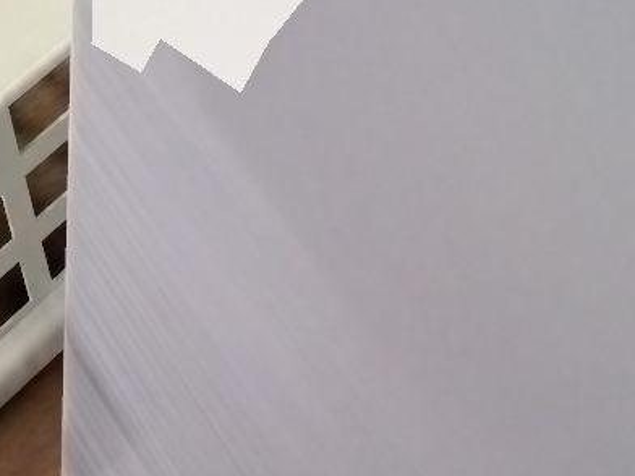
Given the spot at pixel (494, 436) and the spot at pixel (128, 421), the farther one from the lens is the spot at pixel (128, 421).
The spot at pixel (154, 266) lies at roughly 31 cm from the camera.
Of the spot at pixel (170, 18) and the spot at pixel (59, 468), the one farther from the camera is the spot at pixel (59, 468).
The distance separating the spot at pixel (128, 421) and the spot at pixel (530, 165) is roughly 13 cm.
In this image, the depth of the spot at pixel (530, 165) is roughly 24 cm.
